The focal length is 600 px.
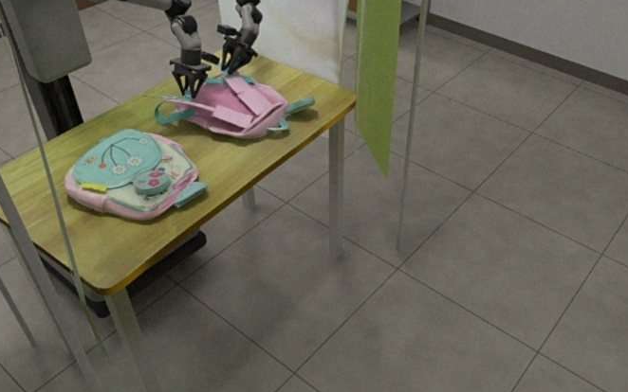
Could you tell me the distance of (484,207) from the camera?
260.5 cm

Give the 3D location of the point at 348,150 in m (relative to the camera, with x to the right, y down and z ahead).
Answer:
(0.172, -0.226, 2.931)

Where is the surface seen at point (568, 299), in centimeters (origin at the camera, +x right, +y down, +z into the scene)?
(96.5, 39.3, 221.9)

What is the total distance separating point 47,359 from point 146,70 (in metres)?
1.92

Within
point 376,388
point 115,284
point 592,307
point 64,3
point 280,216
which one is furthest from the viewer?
point 280,216

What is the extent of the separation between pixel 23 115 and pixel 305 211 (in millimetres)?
1643

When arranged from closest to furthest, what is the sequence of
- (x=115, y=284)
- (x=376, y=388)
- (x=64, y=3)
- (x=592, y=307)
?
(x=115, y=284)
(x=64, y=3)
(x=376, y=388)
(x=592, y=307)

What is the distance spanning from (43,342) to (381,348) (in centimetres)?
117.4

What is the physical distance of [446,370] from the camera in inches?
79.22

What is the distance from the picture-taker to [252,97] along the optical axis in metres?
1.81

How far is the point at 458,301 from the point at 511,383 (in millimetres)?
363

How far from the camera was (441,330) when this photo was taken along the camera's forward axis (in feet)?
6.99

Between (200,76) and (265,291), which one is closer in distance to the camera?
(200,76)

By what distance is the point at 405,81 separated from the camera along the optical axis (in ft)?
11.15

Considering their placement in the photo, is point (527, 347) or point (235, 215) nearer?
point (527, 347)

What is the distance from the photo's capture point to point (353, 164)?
9.344 feet

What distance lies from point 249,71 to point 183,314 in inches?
35.77

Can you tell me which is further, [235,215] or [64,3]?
[235,215]

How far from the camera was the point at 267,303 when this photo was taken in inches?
88.38

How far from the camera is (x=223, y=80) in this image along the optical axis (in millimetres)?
1892

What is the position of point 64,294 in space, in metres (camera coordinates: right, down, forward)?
(-0.928, 0.365, 2.304)

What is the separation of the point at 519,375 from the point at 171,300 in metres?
1.27

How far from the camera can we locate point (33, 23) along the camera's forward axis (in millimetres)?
1659
